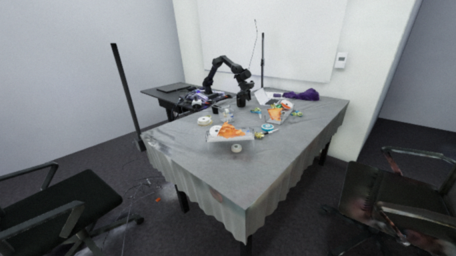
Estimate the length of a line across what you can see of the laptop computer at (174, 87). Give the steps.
True size: about 34.2 cm
Edge pixels: (160, 91), (187, 85)
Size in the image = sqrt((187 - 160)^2 + (91 - 85)^2) = 28 px
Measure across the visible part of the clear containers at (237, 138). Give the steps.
True size: about 25.0 cm
Edge pixels: (206, 140), (255, 137)
Size in the image = sqrt((255 - 206)^2 + (140 - 137)^2) = 49 px
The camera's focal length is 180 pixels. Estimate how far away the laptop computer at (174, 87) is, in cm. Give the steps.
Distance from the camera = focal length * true size / size in the image = 180 * 34.2 / 28 = 219.9 cm
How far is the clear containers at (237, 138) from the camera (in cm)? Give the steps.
Distance from the camera = focal length * true size / size in the image = 180 * 25.0 / 49 = 91.8 cm
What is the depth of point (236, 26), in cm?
210.3
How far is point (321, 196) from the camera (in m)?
1.564
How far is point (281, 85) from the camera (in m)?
2.003
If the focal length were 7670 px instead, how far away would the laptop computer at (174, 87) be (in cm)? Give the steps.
Distance from the camera = focal length * true size / size in the image = 7670 * 34.2 / 28 = 9368.4 cm
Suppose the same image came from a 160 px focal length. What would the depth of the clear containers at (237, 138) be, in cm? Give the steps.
Distance from the camera = focal length * true size / size in the image = 160 * 25.0 / 49 = 81.6 cm
